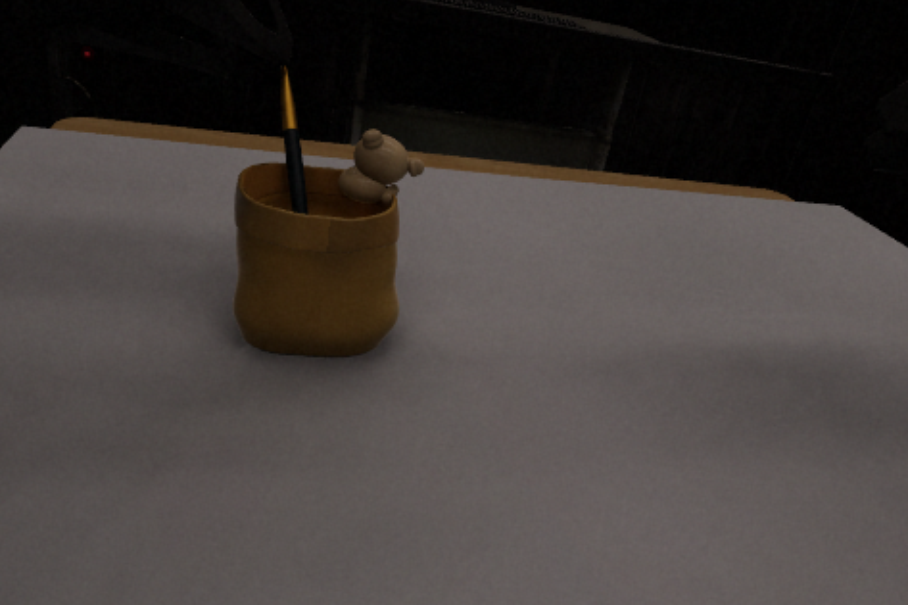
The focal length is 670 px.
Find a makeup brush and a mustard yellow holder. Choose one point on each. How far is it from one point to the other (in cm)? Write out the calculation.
Makeup brush: pixel (292, 168), depth ≈ 33.4 cm
Mustard yellow holder: pixel (298, 275), depth ≈ 30.6 cm
Difference across the image ≈ 5.5 cm
Depth difference = 33.4 - 30.6 = 2.8 cm
Straight-line distance = √(difference across the image² + depth difference²) = √(5.5² + 2.8²) = 6.2 cm
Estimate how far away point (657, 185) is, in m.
0.773
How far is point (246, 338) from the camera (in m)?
0.326
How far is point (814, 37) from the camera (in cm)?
161.9
